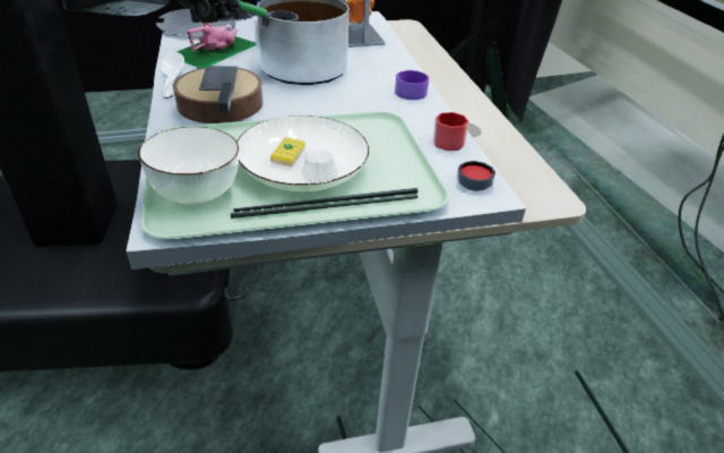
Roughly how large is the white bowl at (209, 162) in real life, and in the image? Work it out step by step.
True span ≈ 10.7 cm
Opposite edges: (141, 165), (237, 165)
Span in the image = 237 − 141 = 96 px
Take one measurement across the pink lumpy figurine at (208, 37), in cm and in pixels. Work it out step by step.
True span ≈ 9.2 cm
Opposite edges: (189, 37), (235, 37)
Span in the image = 235 − 189 = 46 px
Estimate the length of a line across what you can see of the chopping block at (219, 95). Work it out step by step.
True span ≈ 13.5 cm
Opposite edges: (174, 95), (262, 95)
Span in the image = 262 − 174 = 88 px
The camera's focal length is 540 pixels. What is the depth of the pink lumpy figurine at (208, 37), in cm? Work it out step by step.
Distance from the camera = focal length × true span / span in the image = 540 × 9.2 / 46 = 108.0 cm
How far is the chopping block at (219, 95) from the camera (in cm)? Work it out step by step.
Distance from the camera = focal length × true span / span in the image = 540 × 13.5 / 88 = 82.8 cm
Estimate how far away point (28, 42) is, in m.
0.915
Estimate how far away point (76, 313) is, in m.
1.045
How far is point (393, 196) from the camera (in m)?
0.709
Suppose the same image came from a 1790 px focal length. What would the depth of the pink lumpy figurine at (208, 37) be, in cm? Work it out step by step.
Distance from the camera = focal length × true span / span in the image = 1790 × 9.2 / 46 = 358.0 cm
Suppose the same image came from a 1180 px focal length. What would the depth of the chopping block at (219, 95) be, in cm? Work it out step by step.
Distance from the camera = focal length × true span / span in the image = 1180 × 13.5 / 88 = 181.0 cm
